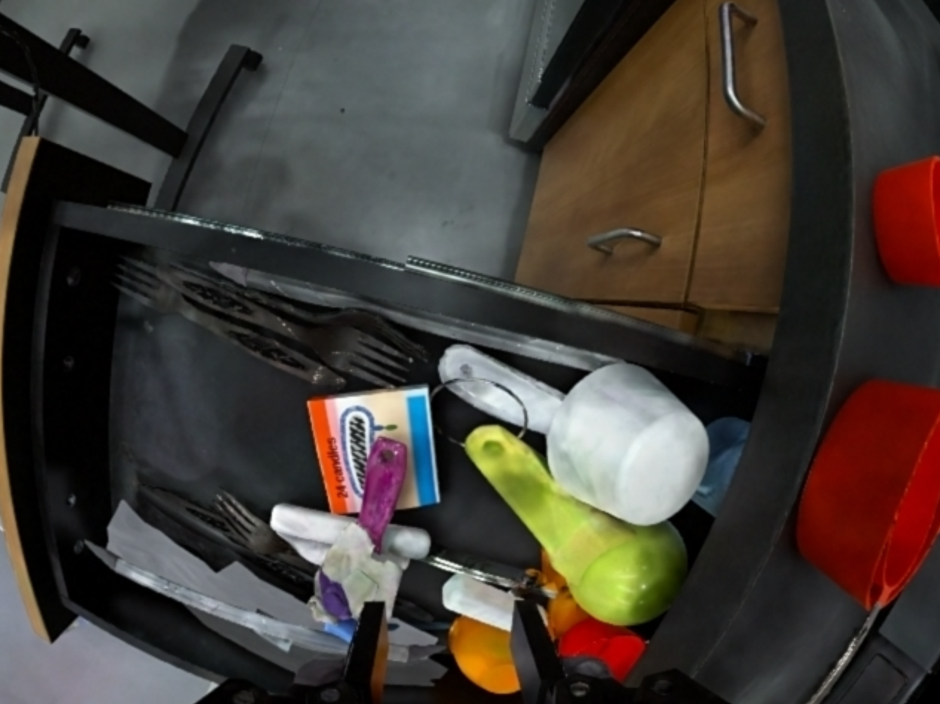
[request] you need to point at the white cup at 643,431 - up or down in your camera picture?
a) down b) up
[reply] b
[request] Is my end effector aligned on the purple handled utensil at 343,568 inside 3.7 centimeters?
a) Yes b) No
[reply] b
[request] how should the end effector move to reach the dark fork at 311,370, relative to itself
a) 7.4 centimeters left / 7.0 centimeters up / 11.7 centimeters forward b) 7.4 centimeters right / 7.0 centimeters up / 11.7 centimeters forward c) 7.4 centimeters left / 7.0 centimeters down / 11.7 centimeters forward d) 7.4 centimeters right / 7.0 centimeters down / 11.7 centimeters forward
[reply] a
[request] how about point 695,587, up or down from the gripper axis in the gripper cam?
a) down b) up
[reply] a
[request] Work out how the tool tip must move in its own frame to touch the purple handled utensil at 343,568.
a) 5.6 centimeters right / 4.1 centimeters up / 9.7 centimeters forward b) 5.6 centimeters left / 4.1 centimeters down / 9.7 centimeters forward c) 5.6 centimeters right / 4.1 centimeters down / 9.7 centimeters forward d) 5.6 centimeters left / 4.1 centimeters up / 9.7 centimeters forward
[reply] b
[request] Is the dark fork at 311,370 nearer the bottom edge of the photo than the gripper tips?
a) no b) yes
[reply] a
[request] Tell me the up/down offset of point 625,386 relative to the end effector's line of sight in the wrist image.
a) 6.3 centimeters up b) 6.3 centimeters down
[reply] a
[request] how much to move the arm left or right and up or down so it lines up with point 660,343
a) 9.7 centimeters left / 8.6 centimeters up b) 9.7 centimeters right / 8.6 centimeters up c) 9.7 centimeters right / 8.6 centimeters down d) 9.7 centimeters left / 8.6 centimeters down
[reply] b
